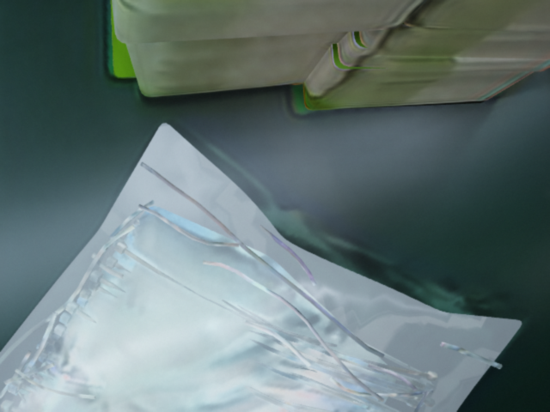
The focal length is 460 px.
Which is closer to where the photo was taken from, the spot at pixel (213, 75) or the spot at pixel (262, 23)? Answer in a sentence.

In this photo, of the spot at pixel (213, 75) and the spot at pixel (262, 23), the one closer to the camera is the spot at pixel (262, 23).

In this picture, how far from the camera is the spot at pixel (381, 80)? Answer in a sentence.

The spot at pixel (381, 80) appears at a camera distance of 21.5 cm.

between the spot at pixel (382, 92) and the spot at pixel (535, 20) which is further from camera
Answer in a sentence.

Ranking the spot at pixel (382, 92) and the spot at pixel (535, 20) by depth, the farther comes out as the spot at pixel (382, 92).

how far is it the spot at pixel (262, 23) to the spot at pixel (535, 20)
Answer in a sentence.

A straight line from the spot at pixel (262, 23) to the spot at pixel (535, 20) would be 10.2 cm long.

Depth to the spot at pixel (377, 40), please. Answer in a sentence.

The range from the camera to the spot at pixel (377, 40) is 18.2 cm.

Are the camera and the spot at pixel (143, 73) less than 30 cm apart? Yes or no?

Yes.

